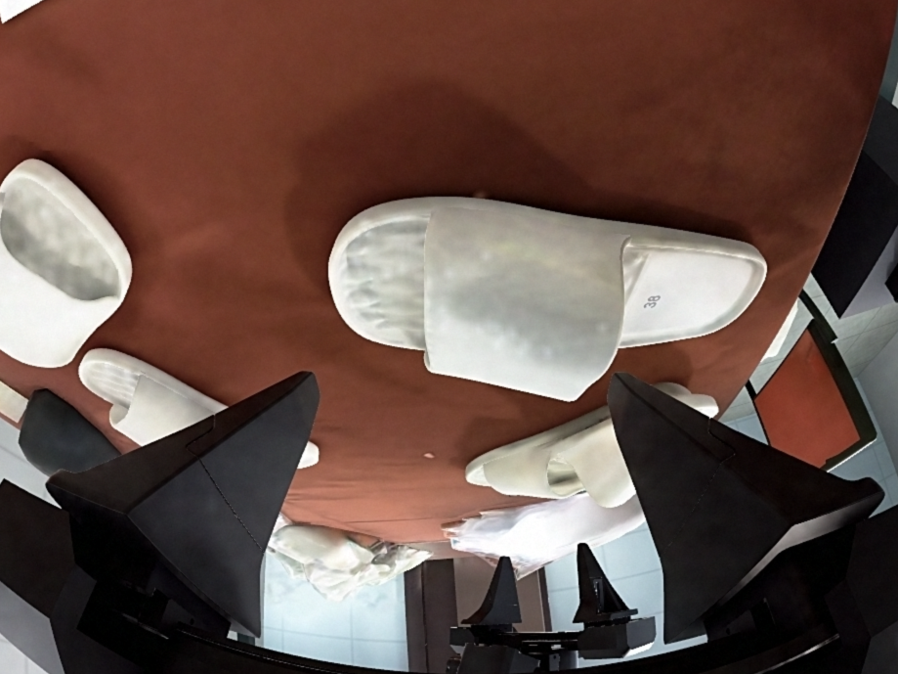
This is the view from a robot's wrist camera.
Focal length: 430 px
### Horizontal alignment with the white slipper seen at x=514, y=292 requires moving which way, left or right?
Right

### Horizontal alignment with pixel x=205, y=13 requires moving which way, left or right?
Left

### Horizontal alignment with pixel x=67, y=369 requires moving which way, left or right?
Left

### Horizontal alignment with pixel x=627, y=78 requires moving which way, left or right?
Right

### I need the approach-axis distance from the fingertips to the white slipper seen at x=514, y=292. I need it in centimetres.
3.6 cm

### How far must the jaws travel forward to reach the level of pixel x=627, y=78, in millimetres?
63 mm

